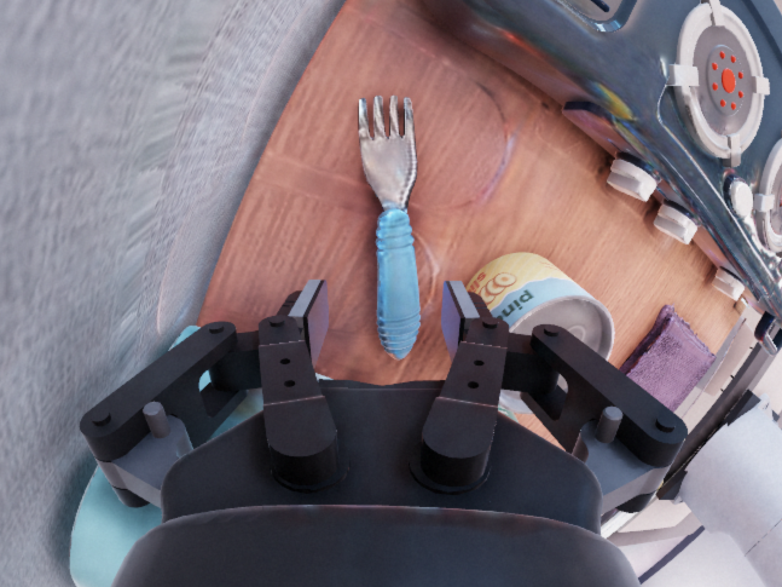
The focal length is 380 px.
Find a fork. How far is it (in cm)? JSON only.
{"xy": [395, 253], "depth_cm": 17.6}
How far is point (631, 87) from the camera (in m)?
0.130
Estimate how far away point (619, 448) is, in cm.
6.8
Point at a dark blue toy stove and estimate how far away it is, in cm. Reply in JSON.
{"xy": [659, 82], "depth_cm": 12.9}
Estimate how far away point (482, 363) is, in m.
0.085
